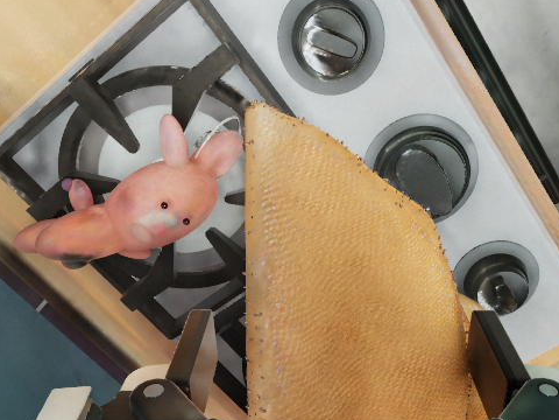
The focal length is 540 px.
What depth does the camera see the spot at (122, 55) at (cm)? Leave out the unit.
26.5
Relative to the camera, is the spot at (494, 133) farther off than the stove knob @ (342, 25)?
yes
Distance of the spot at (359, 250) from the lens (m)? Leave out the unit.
0.168
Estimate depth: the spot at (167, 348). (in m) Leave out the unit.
0.347
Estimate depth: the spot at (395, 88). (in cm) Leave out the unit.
26.6
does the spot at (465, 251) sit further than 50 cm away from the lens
no
